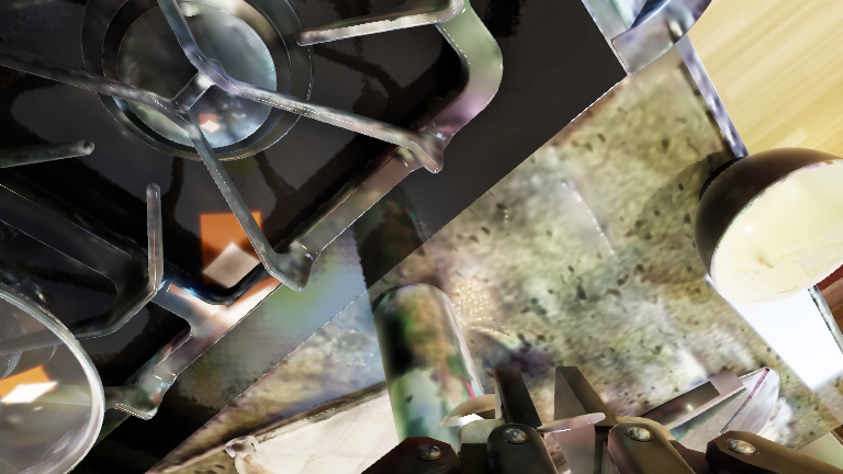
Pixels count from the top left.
Input: left or right for the stove grate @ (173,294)
Tell me briefly.
Output: It's left for the stove grate.
Input: Is the bowl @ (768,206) on the gripper's right or left side? Tell me briefly.
Output: right
Input: tcp to the bowl along the approach axis, how far
Use cm. Tell me briefly.
Output: 26.1 cm more.
Input: Vertical misalignment, gripper frame, to the bowl: how much and which way? Use cm. Tell me briefly.
Output: Roughly 2.4 cm up.
Input: Estimate the distance from the camera to the stove grate. Use cm. Tell me briefly.
Output: It's 33.3 cm away.
